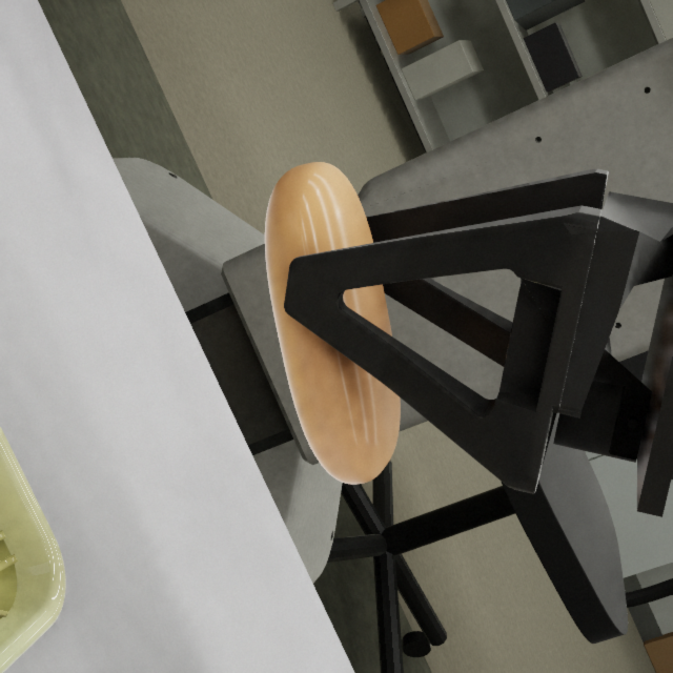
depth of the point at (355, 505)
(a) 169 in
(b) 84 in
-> b
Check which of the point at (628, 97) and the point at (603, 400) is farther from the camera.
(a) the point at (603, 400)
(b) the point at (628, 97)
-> b
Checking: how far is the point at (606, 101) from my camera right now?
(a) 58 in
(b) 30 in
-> b
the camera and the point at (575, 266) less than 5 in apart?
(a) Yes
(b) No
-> b
